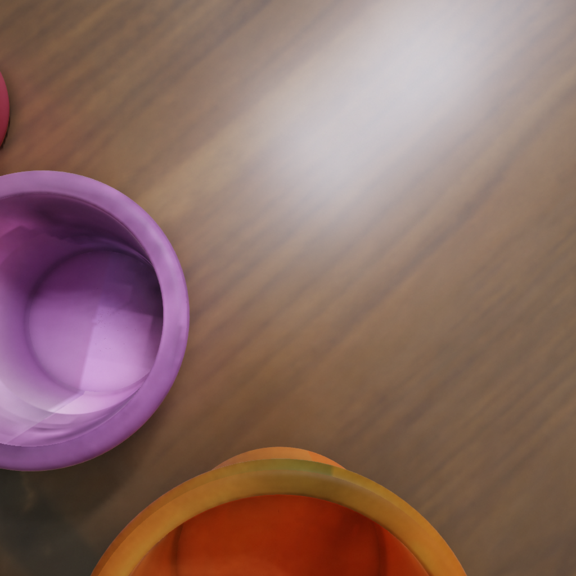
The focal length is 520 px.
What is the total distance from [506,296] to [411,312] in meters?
0.03

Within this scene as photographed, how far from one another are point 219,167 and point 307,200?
0.03 m

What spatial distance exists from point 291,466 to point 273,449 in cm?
3.4

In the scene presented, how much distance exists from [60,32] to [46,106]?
0.079 feet

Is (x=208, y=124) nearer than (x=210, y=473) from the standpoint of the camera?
No

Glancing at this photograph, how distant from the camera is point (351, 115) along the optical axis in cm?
16.7

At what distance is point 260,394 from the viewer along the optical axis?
15.9 centimetres

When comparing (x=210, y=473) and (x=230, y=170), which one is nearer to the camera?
(x=210, y=473)

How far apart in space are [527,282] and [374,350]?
0.176 feet

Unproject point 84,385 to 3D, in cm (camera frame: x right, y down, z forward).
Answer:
(-6.1, 2.9, 15.6)

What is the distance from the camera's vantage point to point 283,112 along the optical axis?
0.17m

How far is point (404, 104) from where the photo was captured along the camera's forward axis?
0.17m

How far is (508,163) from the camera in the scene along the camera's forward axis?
16.8cm

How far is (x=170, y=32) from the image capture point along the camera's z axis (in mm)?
166

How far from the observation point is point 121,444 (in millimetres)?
156

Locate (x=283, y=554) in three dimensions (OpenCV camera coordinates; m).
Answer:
(-0.001, 0.056, 0.109)

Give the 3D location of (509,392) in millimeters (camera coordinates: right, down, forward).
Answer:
(69, 32, 163)

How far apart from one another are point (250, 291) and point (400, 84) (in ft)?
0.27

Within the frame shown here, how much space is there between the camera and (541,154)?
0.17m

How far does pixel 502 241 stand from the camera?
6.54 inches

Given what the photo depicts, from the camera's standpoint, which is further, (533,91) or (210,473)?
(533,91)
